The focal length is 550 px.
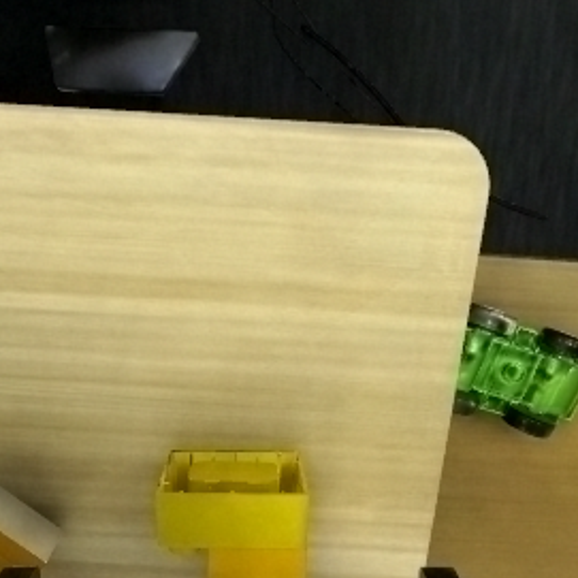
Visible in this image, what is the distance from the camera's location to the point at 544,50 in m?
1.025

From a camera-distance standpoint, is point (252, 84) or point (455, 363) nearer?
point (455, 363)

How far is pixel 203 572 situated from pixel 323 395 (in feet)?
0.285

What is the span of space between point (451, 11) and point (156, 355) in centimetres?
99.7

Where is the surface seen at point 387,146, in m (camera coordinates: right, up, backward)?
(0.030, 0.043, -0.181)

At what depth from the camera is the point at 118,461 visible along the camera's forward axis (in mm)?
191

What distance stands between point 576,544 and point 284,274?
12.58 inches

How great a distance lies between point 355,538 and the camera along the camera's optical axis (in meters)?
0.202

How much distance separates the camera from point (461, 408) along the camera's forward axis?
1.002 ft

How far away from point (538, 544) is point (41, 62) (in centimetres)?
101.6

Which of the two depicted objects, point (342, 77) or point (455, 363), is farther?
point (342, 77)

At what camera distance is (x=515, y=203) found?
106.1cm

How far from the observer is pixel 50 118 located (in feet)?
0.568

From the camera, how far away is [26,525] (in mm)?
182

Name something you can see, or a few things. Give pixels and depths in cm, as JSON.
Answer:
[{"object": "yellow block", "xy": [259, 485], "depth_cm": 17.0}, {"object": "green toy car", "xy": [534, 404], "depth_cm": 31.9}]

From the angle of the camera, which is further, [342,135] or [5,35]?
[5,35]

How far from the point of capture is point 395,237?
0.609 ft

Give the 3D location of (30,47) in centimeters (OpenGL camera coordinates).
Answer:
(-44.2, 40.1, -96.6)
